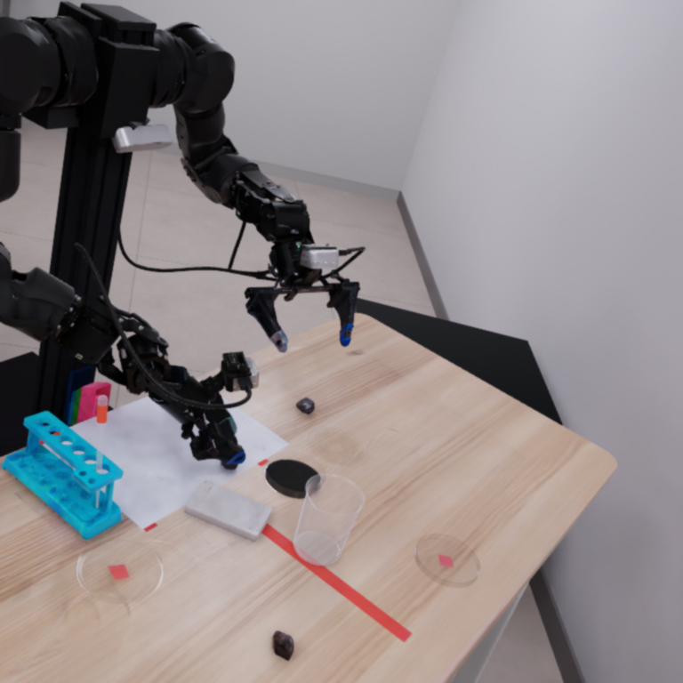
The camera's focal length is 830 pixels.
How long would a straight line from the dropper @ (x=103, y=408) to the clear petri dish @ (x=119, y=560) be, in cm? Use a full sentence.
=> The distance separating the dropper @ (x=103, y=408) and the clear petri dish @ (x=119, y=560) is roughly 18.1 cm.
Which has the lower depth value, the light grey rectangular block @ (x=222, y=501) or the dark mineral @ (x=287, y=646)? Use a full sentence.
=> Between the light grey rectangular block @ (x=222, y=501) and the dark mineral @ (x=287, y=646), the one that comes first in depth is the dark mineral.
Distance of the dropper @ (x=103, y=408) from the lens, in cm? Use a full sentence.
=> The z-distance from the camera to the dropper @ (x=103, y=408) is 95.3 cm.
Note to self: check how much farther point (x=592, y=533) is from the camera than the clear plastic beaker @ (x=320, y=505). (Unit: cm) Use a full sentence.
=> Taking the clear plastic beaker @ (x=320, y=505) as the reference, point (x=592, y=533) is farther away by 94.1 cm.
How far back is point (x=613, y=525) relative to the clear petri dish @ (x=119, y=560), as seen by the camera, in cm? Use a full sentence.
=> Point (x=613, y=525) sits deeper in the scene than the clear petri dish @ (x=119, y=560), by 97.6 cm.
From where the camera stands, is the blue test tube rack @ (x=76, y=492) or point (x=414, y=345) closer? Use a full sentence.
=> Between the blue test tube rack @ (x=76, y=492) and point (x=414, y=345), the one that comes first in depth is the blue test tube rack @ (x=76, y=492).
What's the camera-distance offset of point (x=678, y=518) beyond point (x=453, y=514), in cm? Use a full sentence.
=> Point (x=678, y=518) sits deeper in the scene than point (x=453, y=514), by 49.5 cm.
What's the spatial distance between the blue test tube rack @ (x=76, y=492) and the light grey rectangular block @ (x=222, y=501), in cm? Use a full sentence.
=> Measured in 3D, the distance from the blue test tube rack @ (x=76, y=492) to the light grey rectangular block @ (x=222, y=501) is 18.5 cm.
